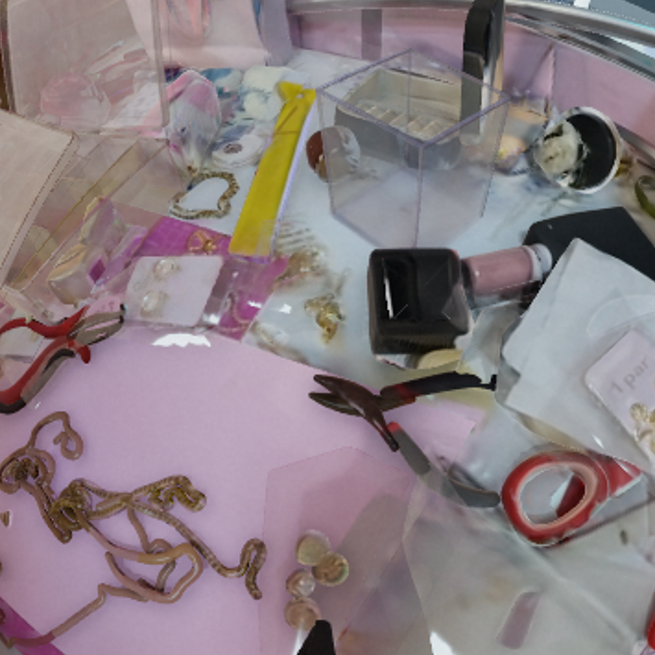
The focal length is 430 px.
is the clear organizer box located at <24, 155> more right than the gripper fingers
Yes or no? Answer: No.
is the white earring card located at <198, 272> more right than the gripper fingers
Yes or no? Answer: No.
is the point at <207, 504> more right than the gripper fingers
Yes or no? Answer: No.
is the pink paper sheet located at <261, 410> more right than the gripper fingers
Yes or no? Answer: No.
is the clear acrylic container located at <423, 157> more right than the gripper fingers
Yes or no? Answer: Yes.
is the red scissors located at <600, 476> more right than the gripper fingers
Yes or no? Answer: Yes.
